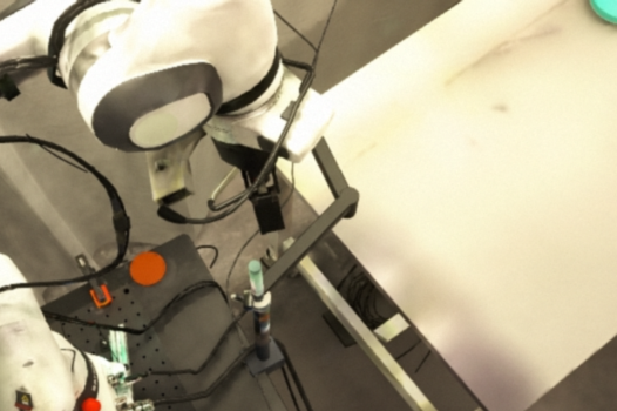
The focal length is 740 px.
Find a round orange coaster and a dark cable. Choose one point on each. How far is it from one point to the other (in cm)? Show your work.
Round orange coaster: at (141, 274), depth ≈ 137.5 cm
Dark cable: at (241, 359), depth ≈ 127.4 cm
Gap across the image ≈ 23.5 cm
Depth gap = 137.5 - 127.4 = 10.1 cm
Distance = sqrt(gap across the image^2 + depth gap^2) = sqrt(23.5^2 + 10.1^2) = 25.6 cm
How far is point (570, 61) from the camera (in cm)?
162.7
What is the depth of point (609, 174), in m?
1.521
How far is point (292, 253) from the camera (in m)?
1.019
